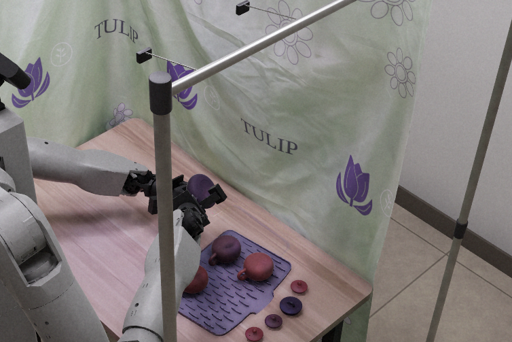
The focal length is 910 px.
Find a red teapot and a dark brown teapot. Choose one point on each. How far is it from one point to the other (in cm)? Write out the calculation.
Red teapot: at (253, 264), depth ~ 240.1 cm
Dark brown teapot: at (224, 243), depth ~ 245.2 cm
Gap in the image plane ~ 9.6 cm
Depth gap = 245.2 - 240.1 = 5.1 cm
Distance = sqrt(gap in the image plane**2 + depth gap**2) = sqrt(9.6**2 + 5.1**2) = 10.9 cm
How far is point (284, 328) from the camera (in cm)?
232.8
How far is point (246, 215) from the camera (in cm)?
262.3
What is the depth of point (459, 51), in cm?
320.5
